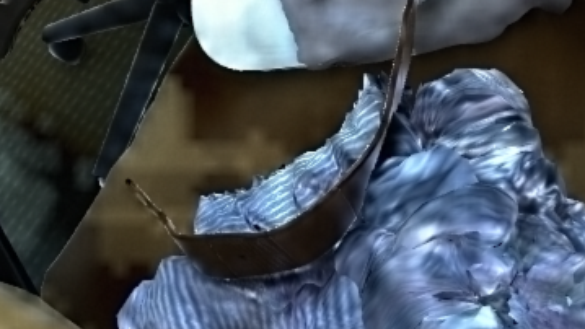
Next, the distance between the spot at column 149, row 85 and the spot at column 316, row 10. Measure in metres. About 0.600 m, straight-line.
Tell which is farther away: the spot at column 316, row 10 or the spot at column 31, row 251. That's the spot at column 31, row 251.
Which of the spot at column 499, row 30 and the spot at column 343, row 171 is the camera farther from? the spot at column 499, row 30
